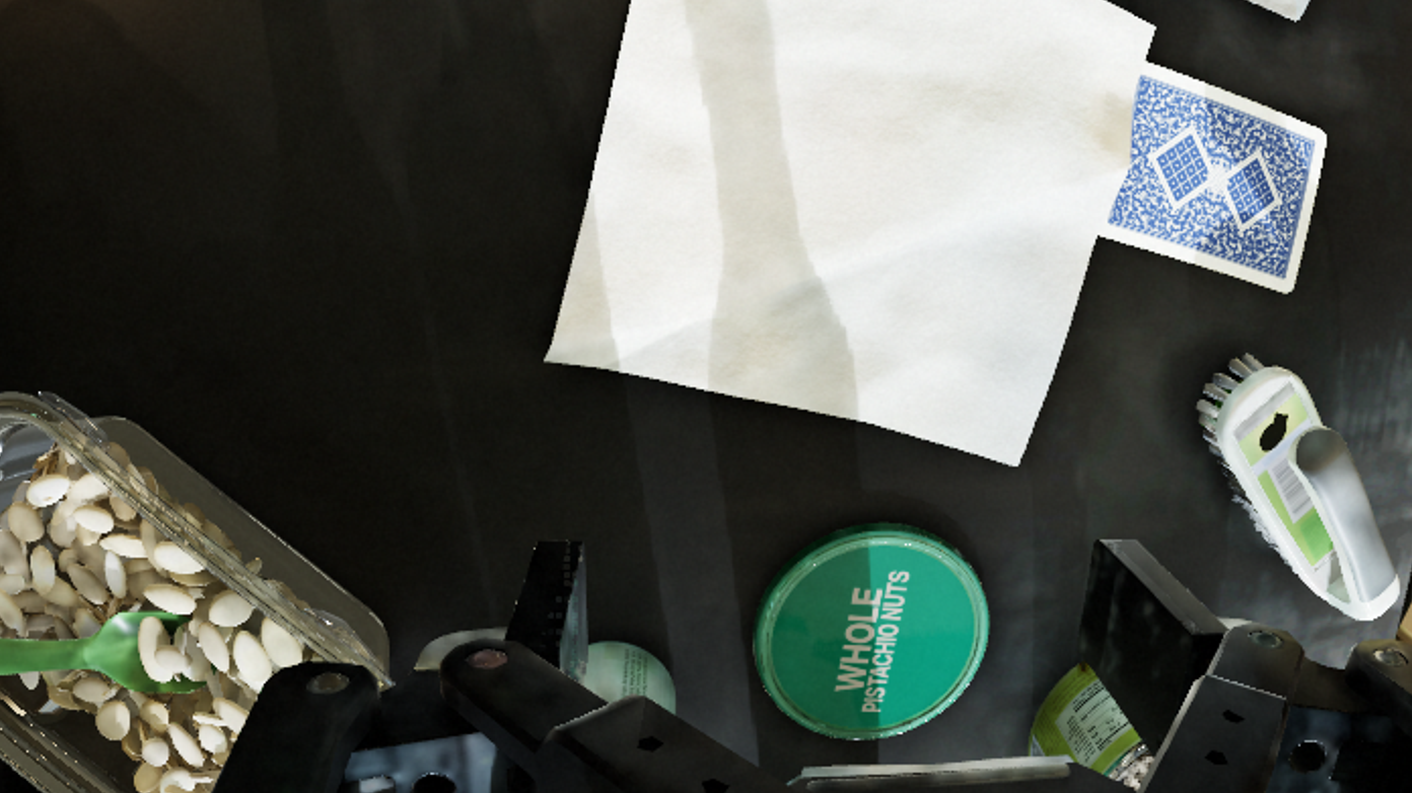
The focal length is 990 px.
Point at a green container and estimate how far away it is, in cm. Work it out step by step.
Position in the image: (891, 666)
Edge pixels: (762, 684), (977, 577)
Apparent size = sqrt((977 - 762)**2 + (684 - 577)**2) = 240 px
True size ~ 8.7 cm
Depth = focal length * true size / apparent size = 990 * 8.7 / 240 = 35.9 cm
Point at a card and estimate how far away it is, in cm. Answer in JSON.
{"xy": [1238, 151], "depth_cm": 29.0}
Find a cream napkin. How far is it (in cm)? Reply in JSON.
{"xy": [909, 82], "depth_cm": 28.4}
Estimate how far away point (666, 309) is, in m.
0.307
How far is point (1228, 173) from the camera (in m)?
0.292
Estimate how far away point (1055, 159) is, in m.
0.284
